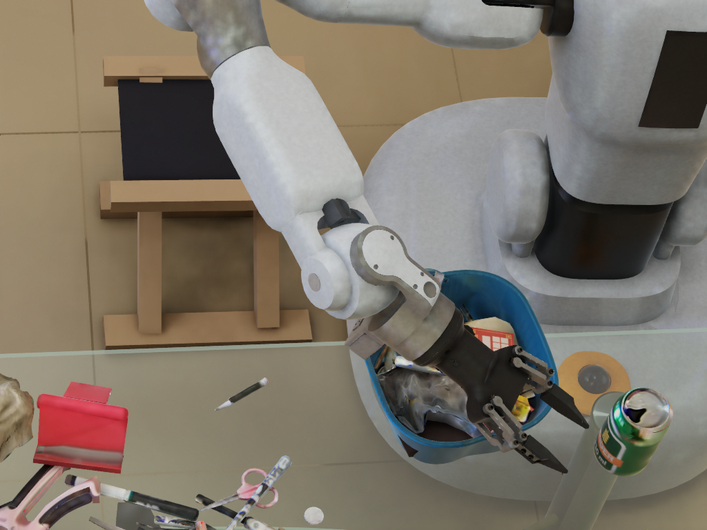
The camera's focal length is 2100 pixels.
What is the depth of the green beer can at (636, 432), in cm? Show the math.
True size: about 6.5 cm
Edges: (607, 416), (658, 445)
Size in pixels = sqrt((658 - 607)^2 + (445 - 416)^2) = 59 px
Distance from the camera = focal length * true size / size in pixels = 2100 * 6.5 / 59 = 231.4 cm
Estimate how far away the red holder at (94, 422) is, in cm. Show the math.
True size: about 9.7 cm
Edges: (38, 420), (126, 431)
Size in pixels = sqrt((126 - 38)^2 + (431 - 420)^2) = 89 px
Distance from the camera = focal length * true size / size in pixels = 2100 * 9.7 / 89 = 228.9 cm
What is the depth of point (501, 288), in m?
2.437
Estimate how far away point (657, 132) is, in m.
2.378
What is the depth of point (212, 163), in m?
2.814
